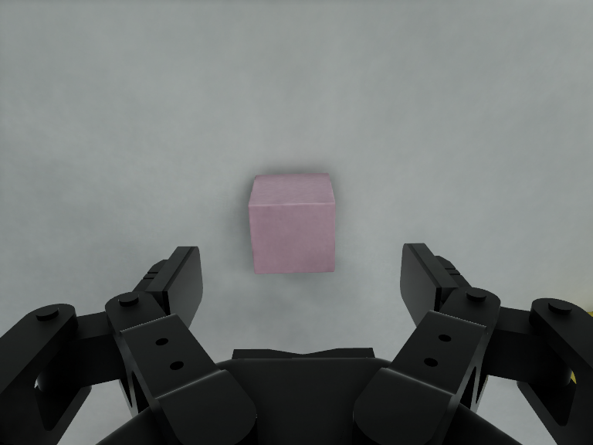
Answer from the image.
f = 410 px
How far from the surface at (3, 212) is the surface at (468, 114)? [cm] 22.7 centimeters.
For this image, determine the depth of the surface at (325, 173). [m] 0.191 meters.
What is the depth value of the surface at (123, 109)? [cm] 17.9 centimeters.
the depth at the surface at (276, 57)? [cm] 16.9 centimeters.
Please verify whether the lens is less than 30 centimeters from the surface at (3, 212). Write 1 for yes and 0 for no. 1
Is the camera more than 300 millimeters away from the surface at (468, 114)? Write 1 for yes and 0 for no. 0
